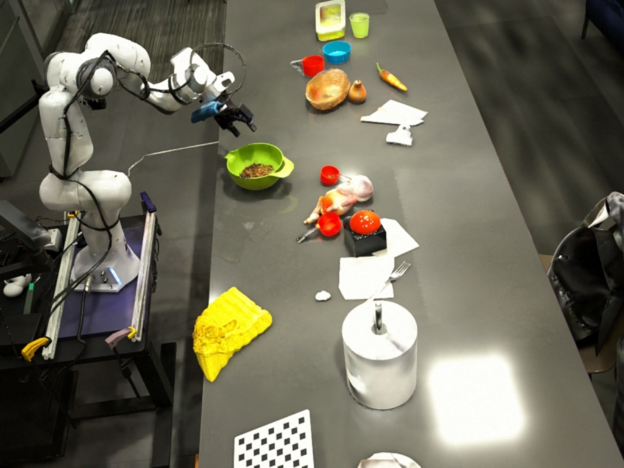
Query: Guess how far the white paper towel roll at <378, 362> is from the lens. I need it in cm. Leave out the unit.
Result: 150
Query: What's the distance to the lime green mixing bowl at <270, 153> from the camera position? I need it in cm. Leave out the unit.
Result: 233
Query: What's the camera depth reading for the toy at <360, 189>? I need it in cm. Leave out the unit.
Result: 214
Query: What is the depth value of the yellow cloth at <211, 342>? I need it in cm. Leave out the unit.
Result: 177
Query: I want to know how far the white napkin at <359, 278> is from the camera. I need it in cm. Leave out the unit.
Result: 196
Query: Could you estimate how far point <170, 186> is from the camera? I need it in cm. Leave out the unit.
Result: 379
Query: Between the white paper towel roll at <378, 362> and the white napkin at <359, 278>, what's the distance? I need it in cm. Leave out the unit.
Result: 48
